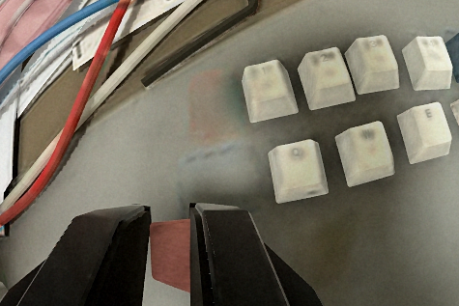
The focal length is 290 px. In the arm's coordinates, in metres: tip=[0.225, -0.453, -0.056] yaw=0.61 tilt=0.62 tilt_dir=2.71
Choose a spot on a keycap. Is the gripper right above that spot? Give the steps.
Keycap: at (320, 93)
Going straight down, the gripper lands at: (207, 216)
Error right in the picture ≈ 0.042 m
Error up in the picture ≈ 0.038 m
Picture right, in the arm's axes = (cos(yaw), sin(yaw)) = (cos(0.61), sin(0.61)) = (0.820, 0.573)
Picture up, in the arm's axes = (-sin(yaw), cos(yaw)) = (-0.573, 0.820)
Move = error right * picture right + error up * picture up = 0.042 * (0.820, 0.573) + 0.038 * (-0.573, 0.820) = (0.013, 0.055) m
Target = tip + move = (0.225, -0.453) + (0.013, 0.055) = (0.238, -0.398) m
Distance to move = sqrt(0.013^2 + 0.055^2) = 0.057 m
Lined up (within 0.02 m)? 0.057 >= 0.02, so no
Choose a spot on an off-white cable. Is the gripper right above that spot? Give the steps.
Off-white cable: at (161, 31)
Going straight down, the gripper lands at: (207, 216)
Error right in the picture ≈ -0.019 m
Error up in the picture ≈ 0.081 m
Picture right, in the arm's axes = (cos(yaw), sin(yaw)) = (cos(0.61), sin(0.61)) = (0.820, 0.573)
Picture up, in the arm's axes = (-sin(yaw), cos(yaw)) = (-0.573, 0.820)
Move = error right * picture right + error up * picture up = -0.019 * (0.820, 0.573) + 0.081 * (-0.573, 0.820) = (-0.062, 0.056) m
Target = tip + move = (0.225, -0.453) + (-0.062, 0.056) = (0.163, -0.397) m
Distance to move = sqrt((-0.062)^2 + 0.056^2) = 0.084 m
Lined up (within 0.02 m)? 0.084 >= 0.02, so no
